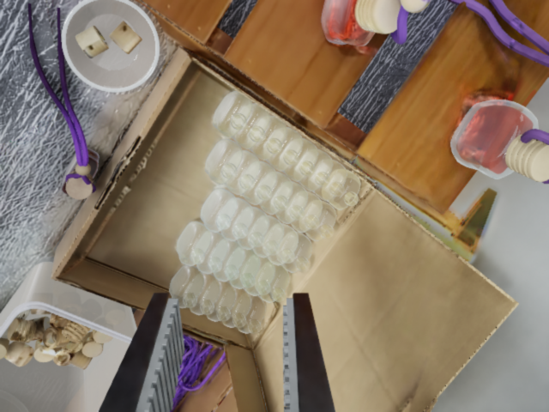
Checking alignment with the loose wooden cap at (x=18, y=330): does the arm go left or right? Answer: left
From the wrist camera, does the spot at (x=515, y=234) show up left or right of the gripper? Answer: right
Should the TCP slide left or right to align with the red perfume bottle at (x=474, y=138)? Answer: right
gripper to the spot at (x=320, y=21) move?? left right up down fwd back
Use centimetres. Answer: right by 3.9; up by 6.5; forward by 16.8
